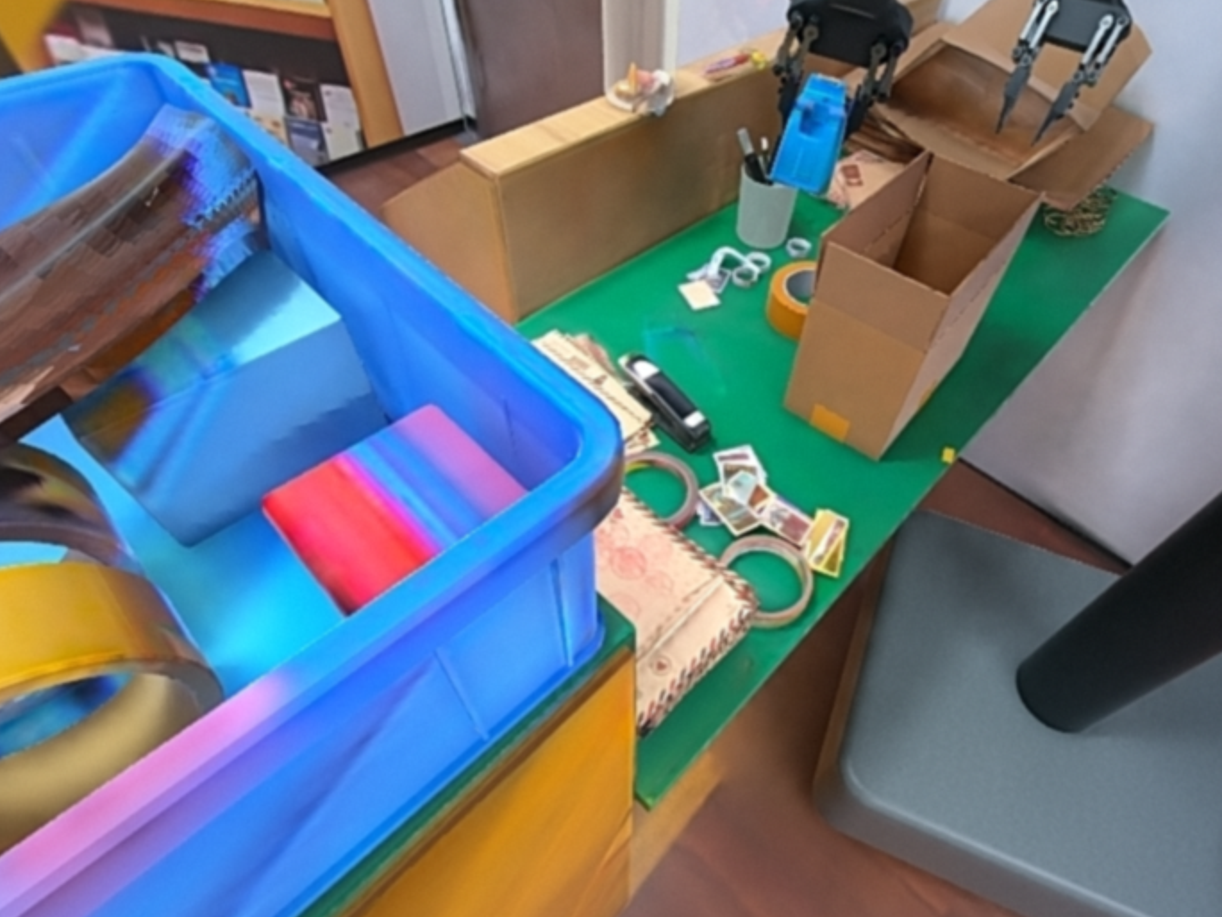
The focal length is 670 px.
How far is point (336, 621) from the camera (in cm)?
27.3
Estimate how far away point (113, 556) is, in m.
0.23
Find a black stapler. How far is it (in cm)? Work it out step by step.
Position in the image: (638, 372)
Opposite edges: (621, 356), (703, 446)
Span in pixels = √((703 − 621)² + (446 − 356)²) = 122 px
Physical span ≈ 13.1 cm
Distance from the camera = focal length × physical span ÷ span in pixels = 670 × 13.1 ÷ 122 = 71.9 cm
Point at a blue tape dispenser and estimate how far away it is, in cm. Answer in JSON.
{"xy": [804, 138], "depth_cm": 55.3}
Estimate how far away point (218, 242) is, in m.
0.26
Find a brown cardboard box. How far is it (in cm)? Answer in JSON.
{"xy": [899, 279], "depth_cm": 56.6}
